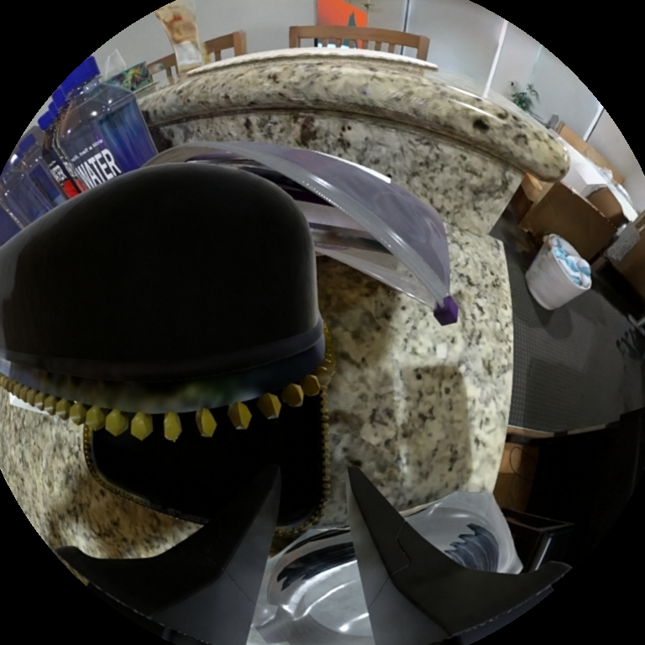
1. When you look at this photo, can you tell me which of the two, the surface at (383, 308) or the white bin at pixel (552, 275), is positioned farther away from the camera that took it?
Probably the white bin at pixel (552, 275).
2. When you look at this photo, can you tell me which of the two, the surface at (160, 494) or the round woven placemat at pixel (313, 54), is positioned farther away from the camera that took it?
Probably the round woven placemat at pixel (313, 54).
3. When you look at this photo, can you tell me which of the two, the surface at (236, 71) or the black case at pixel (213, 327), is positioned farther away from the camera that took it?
Probably the surface at (236, 71).
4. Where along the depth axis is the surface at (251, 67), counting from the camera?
Maybe 104 mm.
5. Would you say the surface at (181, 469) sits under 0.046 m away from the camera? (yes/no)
no
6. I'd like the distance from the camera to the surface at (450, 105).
Roughly 91 mm from the viewpoint.
